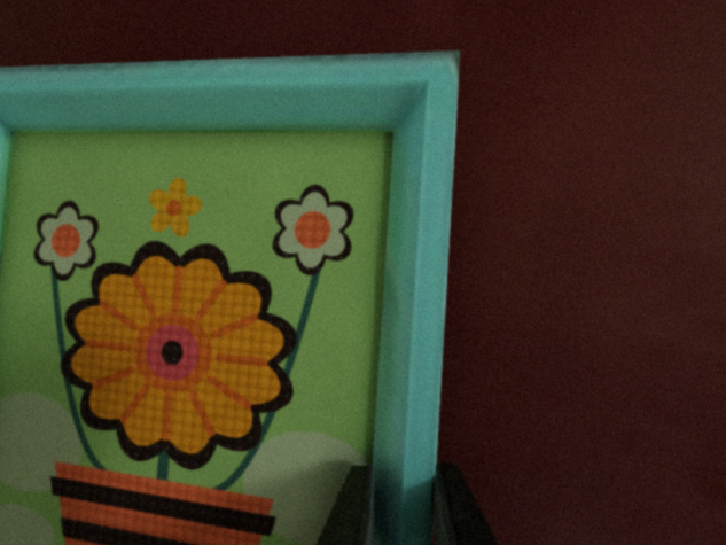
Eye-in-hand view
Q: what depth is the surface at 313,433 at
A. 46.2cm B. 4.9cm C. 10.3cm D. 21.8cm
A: C
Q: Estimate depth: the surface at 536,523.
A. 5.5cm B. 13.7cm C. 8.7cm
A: B
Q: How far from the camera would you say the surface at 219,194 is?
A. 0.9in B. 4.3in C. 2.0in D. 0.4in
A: B
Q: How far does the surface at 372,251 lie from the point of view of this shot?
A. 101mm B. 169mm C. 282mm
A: A
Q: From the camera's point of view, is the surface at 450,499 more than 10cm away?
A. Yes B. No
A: B
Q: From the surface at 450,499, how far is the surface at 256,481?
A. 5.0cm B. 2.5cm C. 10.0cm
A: A
